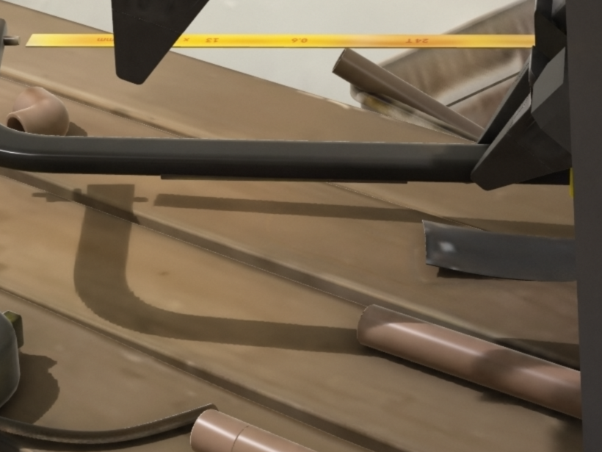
How far into the scene is the dark flat strip at column 506, row 264, counting from the camera?
Answer: Roughly 895 millimetres
Given 4000 millimetres, is the point at column 332, row 6 nearer the camera than that?
Answer: Yes
I need to know: is the point at column 425, row 253 over 500 millimetres from the camera?
Answer: Yes
At what distance from the camera does the point at column 467, row 340 appear?
Answer: Roughly 800 millimetres
